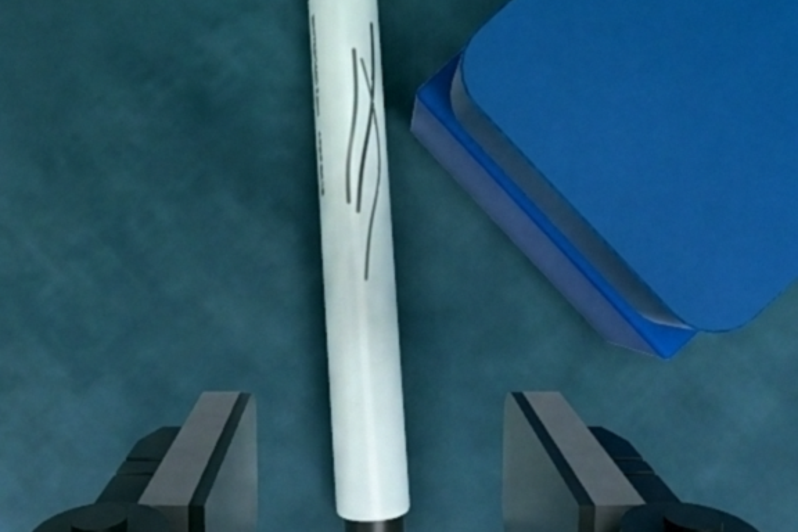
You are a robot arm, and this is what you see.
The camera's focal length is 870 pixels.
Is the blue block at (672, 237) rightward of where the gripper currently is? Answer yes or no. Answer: yes
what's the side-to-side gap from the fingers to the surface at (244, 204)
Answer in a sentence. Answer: The horizontal offset in the image from the tool tip to the surface at (244, 204) is 2.8 centimetres to the left.
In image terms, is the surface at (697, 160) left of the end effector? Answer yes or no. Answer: no
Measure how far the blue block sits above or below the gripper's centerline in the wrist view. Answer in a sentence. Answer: In the eye-in-hand camera, the up/down gap between the gripper's aim and the blue block is 2.9 centimetres up.
